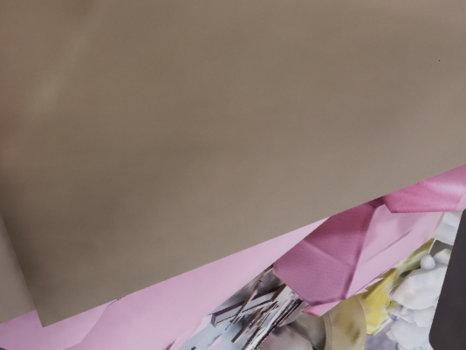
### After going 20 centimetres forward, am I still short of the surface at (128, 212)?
No

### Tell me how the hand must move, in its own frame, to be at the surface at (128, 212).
0.8 centimetres left, then 2.5 centimetres down, then 7.6 centimetres forward

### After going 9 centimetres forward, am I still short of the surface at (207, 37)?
No

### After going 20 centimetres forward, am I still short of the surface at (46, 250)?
No

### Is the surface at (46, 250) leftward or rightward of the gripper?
left

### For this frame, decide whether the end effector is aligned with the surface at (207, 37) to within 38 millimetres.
Yes

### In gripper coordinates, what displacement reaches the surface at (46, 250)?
2.8 centimetres left, then 3.3 centimetres down, then 7.1 centimetres forward

